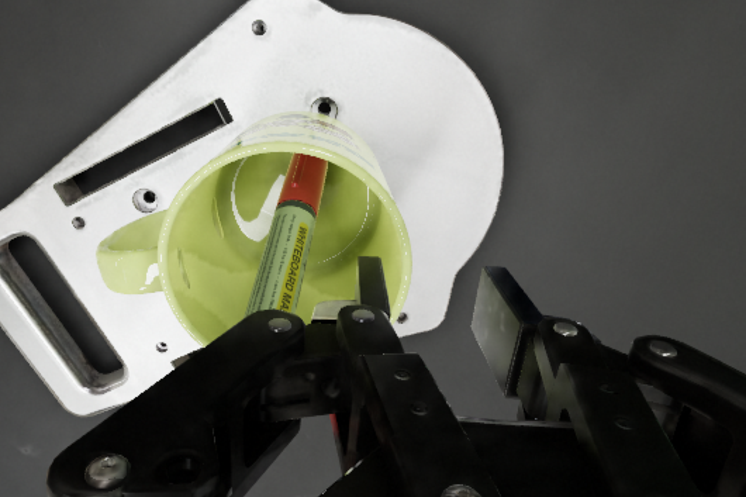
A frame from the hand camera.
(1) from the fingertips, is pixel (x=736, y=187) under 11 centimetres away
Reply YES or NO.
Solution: NO.
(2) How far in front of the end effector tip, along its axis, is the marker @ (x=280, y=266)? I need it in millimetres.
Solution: 34 millimetres.
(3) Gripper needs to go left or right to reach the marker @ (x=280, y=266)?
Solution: Left.
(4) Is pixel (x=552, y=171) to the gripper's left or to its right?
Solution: Right.
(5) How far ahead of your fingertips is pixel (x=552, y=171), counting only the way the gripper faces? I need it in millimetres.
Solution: 133 millimetres.
